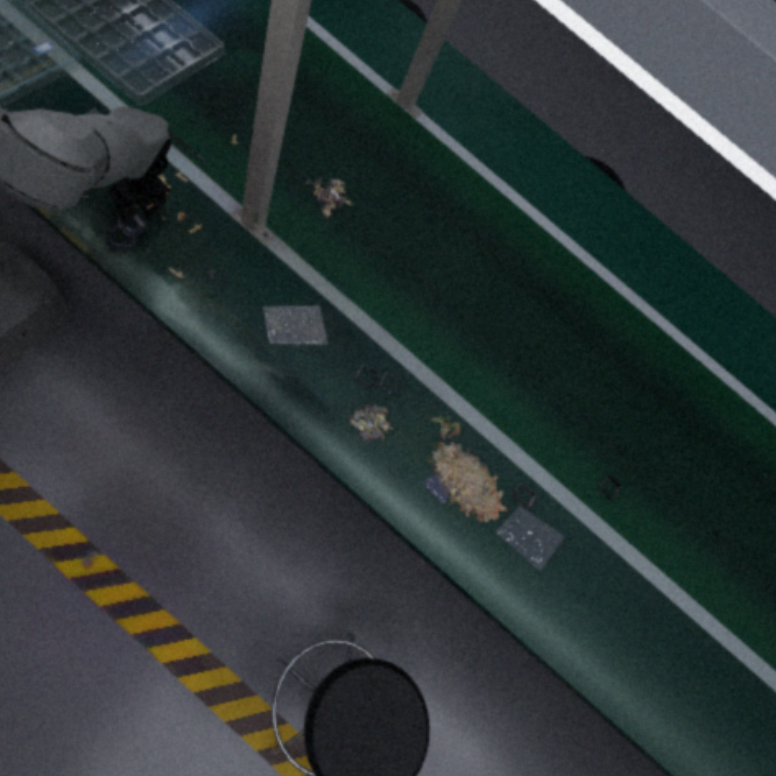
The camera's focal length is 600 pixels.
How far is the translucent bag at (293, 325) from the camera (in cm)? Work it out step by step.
True span: about 13.1 cm
Edge pixels: (266, 325), (323, 325)
Apparent span = 323 - 266 = 57 px
Depth = focal length * true span / apparent span = 600 * 13.1 / 57 = 137.9 cm
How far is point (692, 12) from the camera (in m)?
0.406
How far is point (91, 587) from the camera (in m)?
1.767
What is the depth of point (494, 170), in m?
1.736
